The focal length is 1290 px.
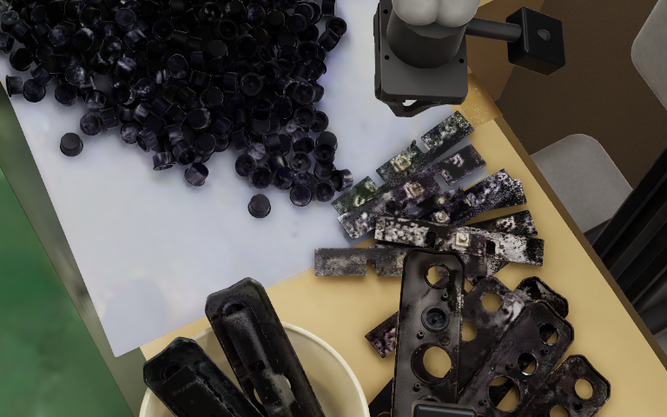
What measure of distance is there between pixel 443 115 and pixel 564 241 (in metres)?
0.162

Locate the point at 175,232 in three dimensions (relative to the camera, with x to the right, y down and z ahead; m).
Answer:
(-0.139, 0.021, 1.140)

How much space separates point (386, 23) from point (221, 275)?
0.281 meters

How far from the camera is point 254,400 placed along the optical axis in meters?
1.030

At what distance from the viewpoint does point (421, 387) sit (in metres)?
0.997

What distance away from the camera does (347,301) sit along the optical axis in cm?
113.1

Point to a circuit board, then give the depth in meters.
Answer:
[531,247], 1.152 meters

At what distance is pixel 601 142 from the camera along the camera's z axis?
206.3 cm

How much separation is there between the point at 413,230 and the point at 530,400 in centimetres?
17.7

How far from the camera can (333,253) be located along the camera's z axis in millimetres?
1134

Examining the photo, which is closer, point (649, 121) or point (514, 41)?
point (514, 41)

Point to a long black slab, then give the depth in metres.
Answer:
[267,360], 1.015 metres

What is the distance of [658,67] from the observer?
1.066 meters

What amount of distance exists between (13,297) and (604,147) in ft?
3.938

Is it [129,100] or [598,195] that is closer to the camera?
[129,100]

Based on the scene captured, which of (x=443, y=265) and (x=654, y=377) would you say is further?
(x=654, y=377)

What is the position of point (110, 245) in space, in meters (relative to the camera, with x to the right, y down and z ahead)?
(-0.194, 0.032, 1.130)

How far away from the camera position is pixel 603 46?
2134 millimetres

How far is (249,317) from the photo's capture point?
100.4cm

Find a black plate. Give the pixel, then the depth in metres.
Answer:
(510,352), 1.109 metres
